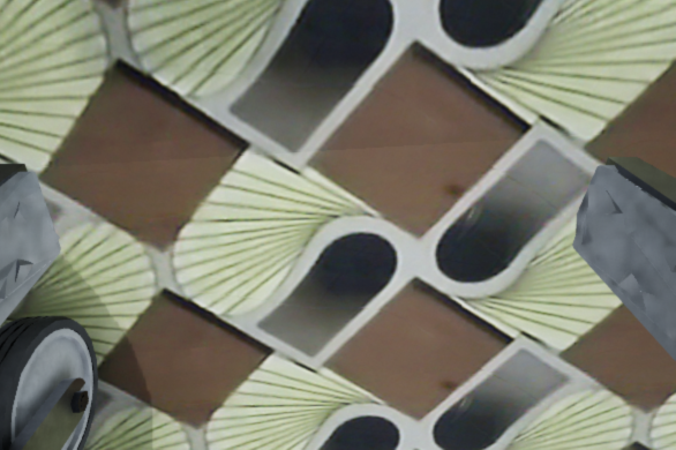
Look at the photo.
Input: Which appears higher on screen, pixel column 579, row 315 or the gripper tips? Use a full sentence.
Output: In the camera image, the gripper tips appear higher than pixel column 579, row 315.
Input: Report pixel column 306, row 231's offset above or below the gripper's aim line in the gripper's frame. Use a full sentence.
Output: According to the wrist camera, pixel column 306, row 231 sits relative to the claw's center line at 0.221 m down.
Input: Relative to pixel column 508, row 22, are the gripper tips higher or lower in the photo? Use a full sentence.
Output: The gripper tips are lower in the photo.
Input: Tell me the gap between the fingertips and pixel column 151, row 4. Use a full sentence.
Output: Measured from the fingertips, pixel column 151, row 4 is 0.421 m away.
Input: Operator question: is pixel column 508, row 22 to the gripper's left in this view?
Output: Nope.
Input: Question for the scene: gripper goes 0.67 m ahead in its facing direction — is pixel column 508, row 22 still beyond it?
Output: Nope.
